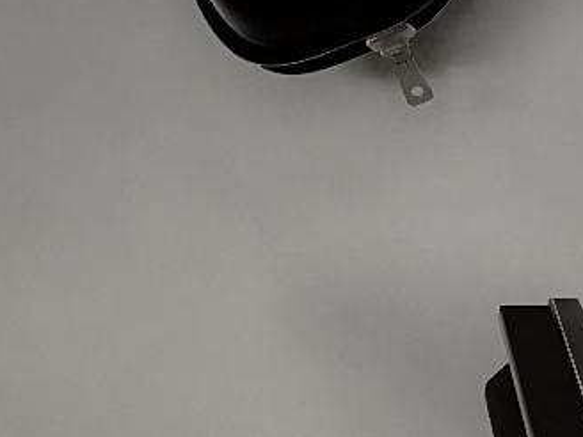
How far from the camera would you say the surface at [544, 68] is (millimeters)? ~197 millimeters.
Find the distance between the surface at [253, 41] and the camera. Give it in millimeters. ~184 millimeters.
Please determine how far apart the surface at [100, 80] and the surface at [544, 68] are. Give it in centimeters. ~11.9 centimeters.
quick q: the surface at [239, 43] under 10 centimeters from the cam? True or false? False.
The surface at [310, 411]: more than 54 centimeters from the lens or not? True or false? False.
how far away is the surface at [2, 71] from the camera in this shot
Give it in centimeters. ~25.3 centimeters.
